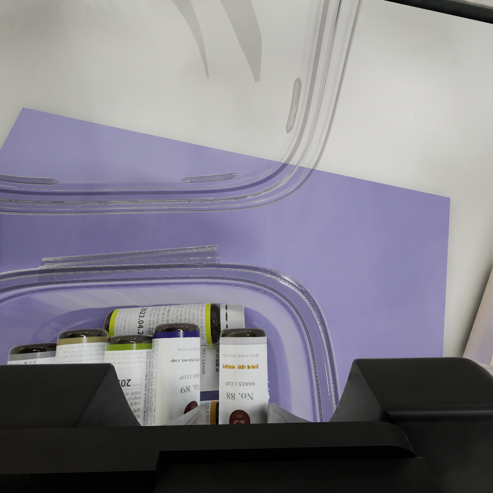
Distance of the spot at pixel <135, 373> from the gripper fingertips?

5.0cm.

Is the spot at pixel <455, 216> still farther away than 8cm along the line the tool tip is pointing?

Yes.

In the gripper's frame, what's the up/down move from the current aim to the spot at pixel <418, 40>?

Up by 18.3cm.

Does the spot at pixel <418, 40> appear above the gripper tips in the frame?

Yes.

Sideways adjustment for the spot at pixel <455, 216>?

Right by 15.4cm.

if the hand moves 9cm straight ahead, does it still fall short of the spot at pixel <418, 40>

Yes.

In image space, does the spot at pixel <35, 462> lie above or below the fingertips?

Below.

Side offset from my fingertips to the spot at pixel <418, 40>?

Right by 15.6cm.

